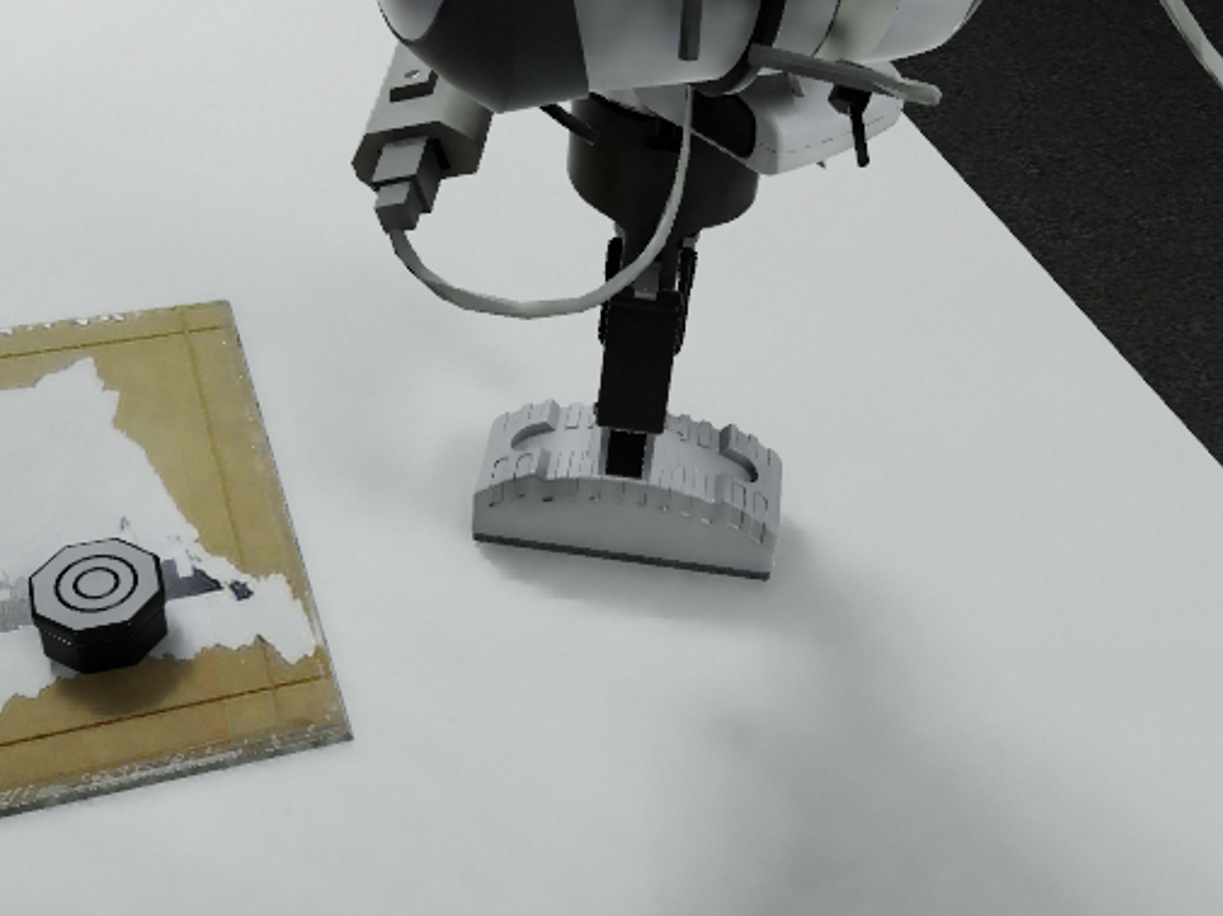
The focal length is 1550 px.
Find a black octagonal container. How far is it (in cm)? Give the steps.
Pixel: (117, 616)
Endpoints: (88, 543), (109, 670)
Span in the image = sqrt((109 - 88)**2 + (670 - 543)**2) = 129 px
Physical span ~ 5.4 cm
Depth = focal length * physical span / span in the image = 1550 * 5.4 / 129 = 64.9 cm
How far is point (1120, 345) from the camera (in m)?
2.19
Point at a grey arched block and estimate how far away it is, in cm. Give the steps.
Pixel: (693, 481)
Endpoints: (482, 463), (779, 504)
Span in the image = sqrt((779 - 482)**2 + (504 - 463)**2) = 300 px
Physical span ~ 13.5 cm
Depth = focal length * physical span / span in the image = 1550 * 13.5 / 300 = 69.8 cm
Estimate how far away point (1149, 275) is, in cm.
233.0
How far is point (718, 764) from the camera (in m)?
0.64
